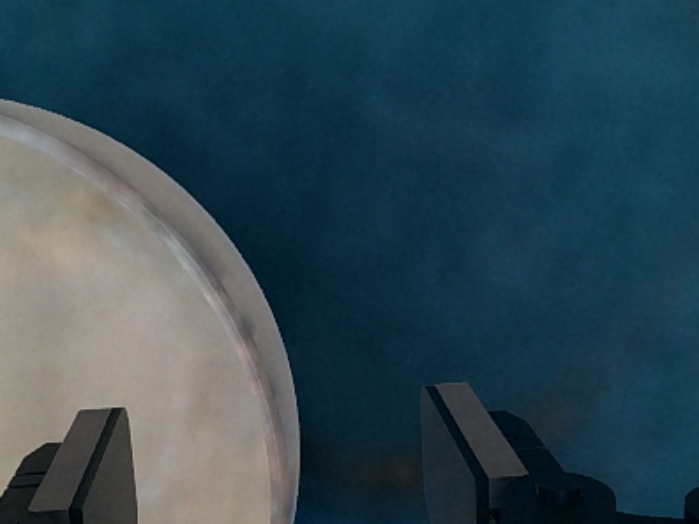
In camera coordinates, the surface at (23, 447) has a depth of 0.206 meters.
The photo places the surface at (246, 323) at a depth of 0.141 meters.
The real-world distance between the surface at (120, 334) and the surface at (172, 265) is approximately 0.022 meters.
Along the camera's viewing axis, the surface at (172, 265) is 0.188 meters out.
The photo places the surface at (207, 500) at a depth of 0.193 meters.
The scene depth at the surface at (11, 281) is 0.198 meters.
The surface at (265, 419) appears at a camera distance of 0.142 meters.
